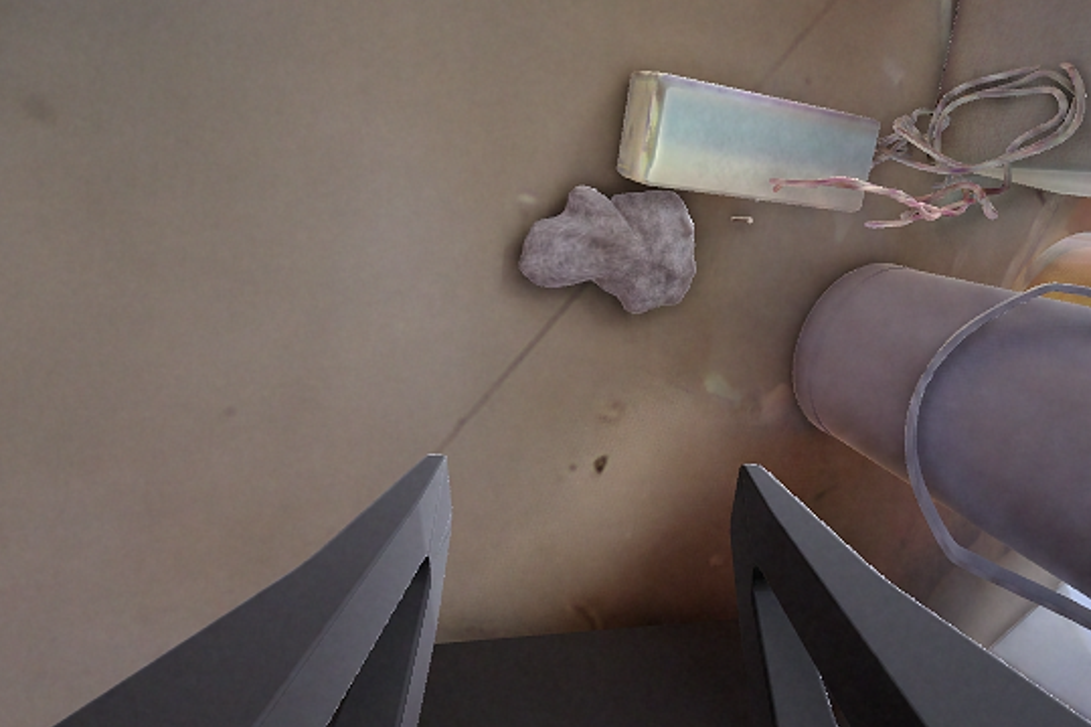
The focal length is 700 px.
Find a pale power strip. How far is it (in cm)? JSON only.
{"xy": [782, 146], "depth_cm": 43.5}
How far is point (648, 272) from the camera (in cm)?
43.3
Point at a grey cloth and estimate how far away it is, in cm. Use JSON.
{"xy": [660, 235], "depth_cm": 42.6}
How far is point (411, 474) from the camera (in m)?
0.097
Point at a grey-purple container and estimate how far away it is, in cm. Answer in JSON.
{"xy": [1059, 426], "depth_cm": 35.7}
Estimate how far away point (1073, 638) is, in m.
0.740
